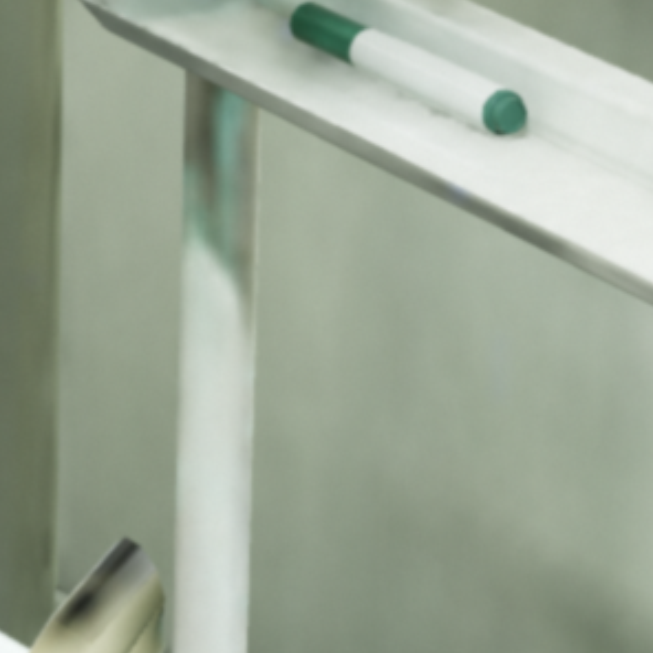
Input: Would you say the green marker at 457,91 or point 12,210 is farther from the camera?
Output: point 12,210
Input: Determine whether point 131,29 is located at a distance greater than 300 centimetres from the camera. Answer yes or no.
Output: no
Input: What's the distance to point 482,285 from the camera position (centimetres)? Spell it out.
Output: two hundred forty-seven centimetres
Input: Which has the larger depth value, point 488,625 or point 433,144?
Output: point 488,625
